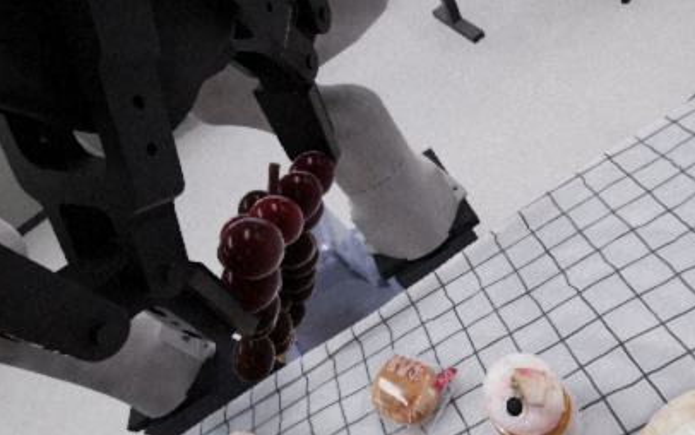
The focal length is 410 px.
Report the depth value at the bread snack seen at (409, 384).
A. 27 cm
B. 44 cm
B.
am i right that pixel (677, 324) is further from camera than the dark grapes seen at (255, 262)
A. No
B. Yes
B.
What is the depth value of pixel (291, 117)?
A. 28 cm
B. 16 cm
B.
Farther one, the pink dessert seen at (534, 389) or pixel (507, 254)?
A. the pink dessert seen at (534, 389)
B. pixel (507, 254)
B.
please estimate depth for pixel (308, 365)
A. 60 cm
B. 21 cm
C. 35 cm
A.
Which of these two is further from the camera: pixel (641, 184), pixel (47, 202)?
A. pixel (47, 202)
B. pixel (641, 184)
B.
Pixel (122, 208) and the pink dessert seen at (534, 389): distance?
A. 18 cm
B. 57 cm
C. 32 cm
D. 10 cm
C.
